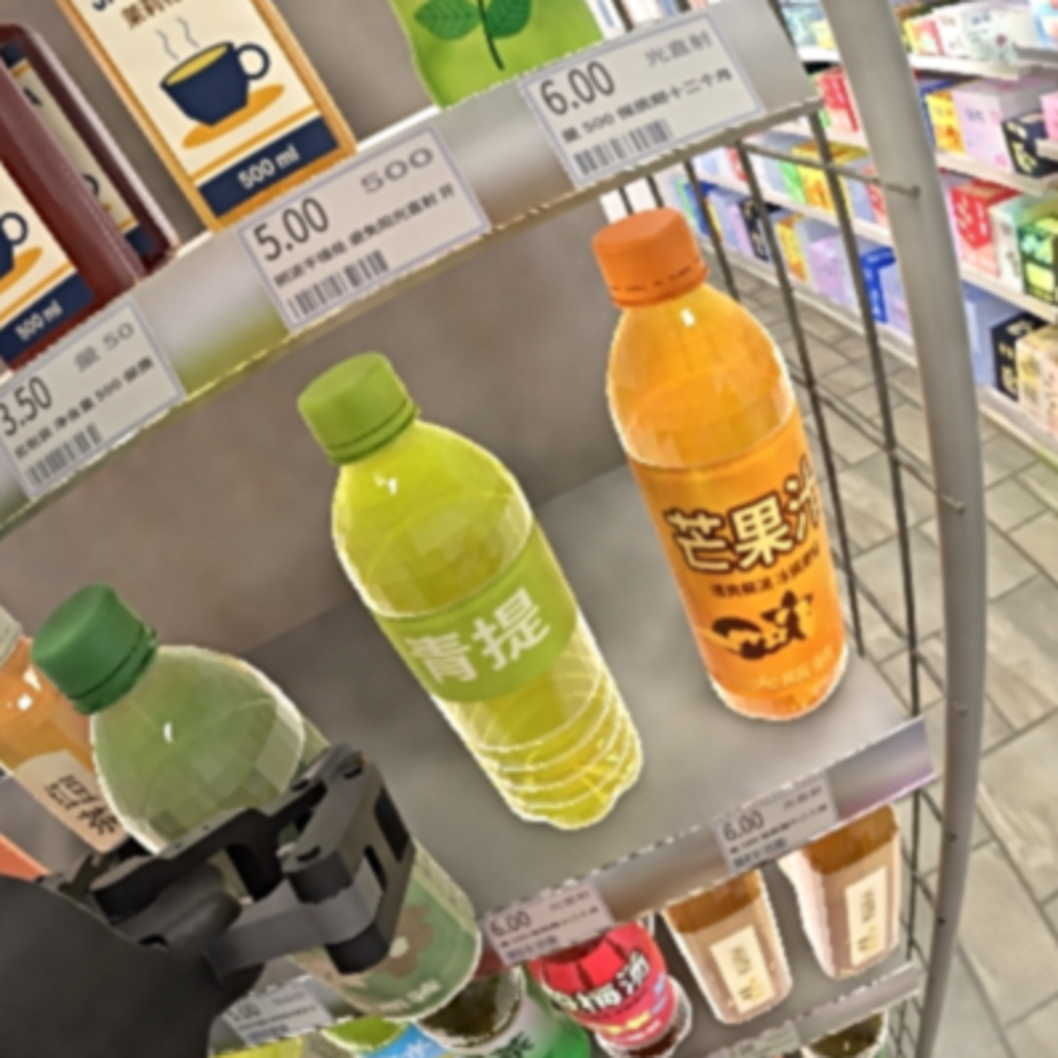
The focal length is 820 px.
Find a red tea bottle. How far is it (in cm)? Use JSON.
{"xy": [25, 267], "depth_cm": 24.3}
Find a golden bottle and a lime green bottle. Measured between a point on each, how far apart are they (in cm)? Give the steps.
Golden bottle: at (190, 27), depth ≈ 19.3 cm
Lime green bottle: at (548, 758), depth ≈ 29.7 cm
Offset across the image ≈ 25.9 cm
Depth offset = 29.7 - 19.3 = 10.4 cm
Straight-line distance = √(offset across the image² + depth offset²) = √(25.9² + 10.4²) = 27.9 cm
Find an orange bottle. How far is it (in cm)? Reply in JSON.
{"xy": [676, 431], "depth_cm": 23.3}
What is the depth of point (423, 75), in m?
0.226
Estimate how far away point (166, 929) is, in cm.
14.5
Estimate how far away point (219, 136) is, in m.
0.216
